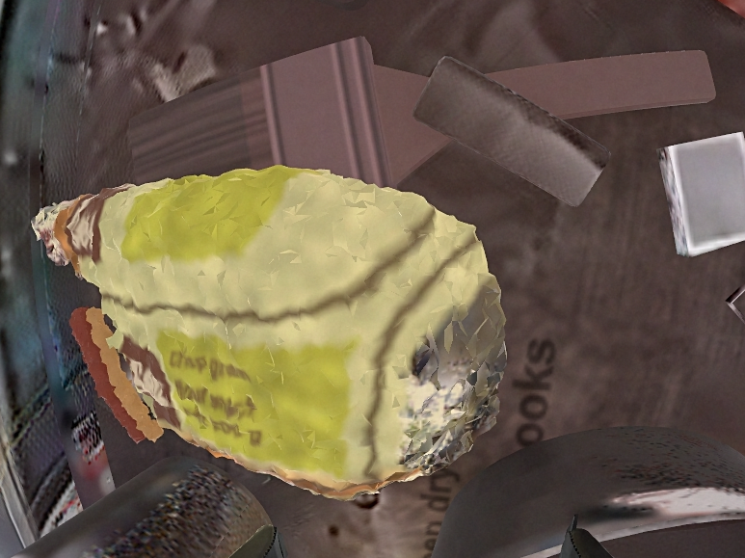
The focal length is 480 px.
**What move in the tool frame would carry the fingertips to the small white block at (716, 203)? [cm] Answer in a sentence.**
Measured from the fingertips in the end effector's frame, the small white block at (716, 203) lies 11.1 cm right, 5.6 cm up and 10.0 cm forward.

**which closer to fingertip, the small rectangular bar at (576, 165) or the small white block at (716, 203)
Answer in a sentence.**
Checking the small rectangular bar at (576, 165) against the small white block at (716, 203), the one nearer my gripper is the small rectangular bar.

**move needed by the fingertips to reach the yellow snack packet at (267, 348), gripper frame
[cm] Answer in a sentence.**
Seen from the gripper's frame, the fingertips reach the yellow snack packet at (267, 348) by moving 5.0 cm left, 1.7 cm up and 6.0 cm forward.

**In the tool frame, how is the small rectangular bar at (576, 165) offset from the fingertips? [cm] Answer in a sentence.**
In the gripper's frame, the offset from the fingertips to the small rectangular bar at (576, 165) is 5.3 cm right, 6.6 cm up and 10.6 cm forward.

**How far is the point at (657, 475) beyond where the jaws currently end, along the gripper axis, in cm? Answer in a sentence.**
The approach-axis offset between the TCP and the point at (657, 475) is 4.7 cm.

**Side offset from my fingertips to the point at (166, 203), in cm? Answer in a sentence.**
Taken left-right from the claw, the point at (166, 203) is located 8.7 cm left.

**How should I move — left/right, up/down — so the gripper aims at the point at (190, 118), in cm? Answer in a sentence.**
Before approaching the point at (190, 118), the arm must first move 10.4 cm left and 8.9 cm up.

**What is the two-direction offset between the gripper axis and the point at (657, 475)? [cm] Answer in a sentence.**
The in-plane displacement from the gripper axis to the point at (657, 475) amounts to 7.8 cm right and 2.8 cm down.

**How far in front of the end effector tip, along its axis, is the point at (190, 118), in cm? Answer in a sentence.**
Depth-wise, along the approach, the point at (190, 118) lies in front of the fingers by 12.5 cm.

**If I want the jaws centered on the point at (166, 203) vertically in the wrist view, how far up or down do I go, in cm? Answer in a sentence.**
Measured in the wrist cam image, the point at (166, 203)'s vertical distance from the end effector's aim line is 6.1 cm up.

